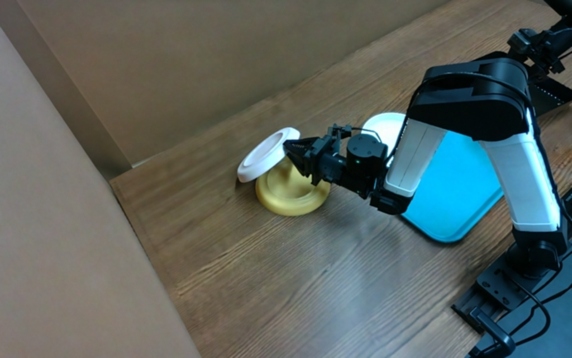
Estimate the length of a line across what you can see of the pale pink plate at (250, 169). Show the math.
Real size ≈ 17.3 cm
Opposite edges: (238, 178), (296, 130)
Apparent size = √((296 - 238)² + (178 - 130)²) = 75 px
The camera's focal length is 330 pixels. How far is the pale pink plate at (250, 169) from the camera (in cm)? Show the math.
Distance = focal length × real size / apparent size = 330 × 17.3 / 75 = 76.1 cm
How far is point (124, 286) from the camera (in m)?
0.39
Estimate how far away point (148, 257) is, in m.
0.74
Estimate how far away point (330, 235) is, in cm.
72.5
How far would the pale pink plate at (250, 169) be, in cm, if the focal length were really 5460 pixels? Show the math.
Distance = focal length × real size / apparent size = 5460 × 17.3 / 75 = 1259.4 cm
